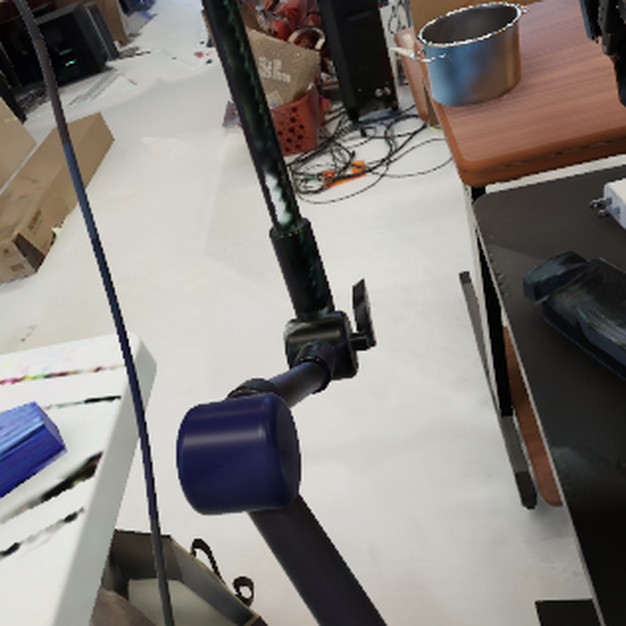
<question>Camera-wise, the silver pot at x=484, y=50 or the black cabinet at x=335, y=2, which is closer?</question>
<answer>silver pot</answer>
<question>Determine the distance from the black cabinet at x=335, y=2 to pixel x=510, y=276. (in millimetres) Number only.</question>
<answer>1854</answer>
<question>depth of pixel x=543, y=165 relative to pixel x=510, y=276, how much more
(in millimetres) Number only.</question>
<answer>77</answer>
<question>Say whether pixel x=543, y=82 is located less than 200mm from the camera that shot this.</question>
<answer>Nope.</answer>
<question>Is it pixel x=145, y=430 or pixel x=587, y=232 that's farther from the camera?</question>
<answer>pixel x=587, y=232</answer>
<question>Depth of pixel x=571, y=2 from the viewer (millimetres)? Number only.</question>
<answer>704</answer>
<question>How far does the silver pot at x=484, y=50 sit from pixel x=543, y=165 (millimetres)? Number only.</question>
<answer>130</answer>
<question>Camera distance of pixel x=321, y=0 (millimetres)? Number only.</question>
<answer>1941</answer>
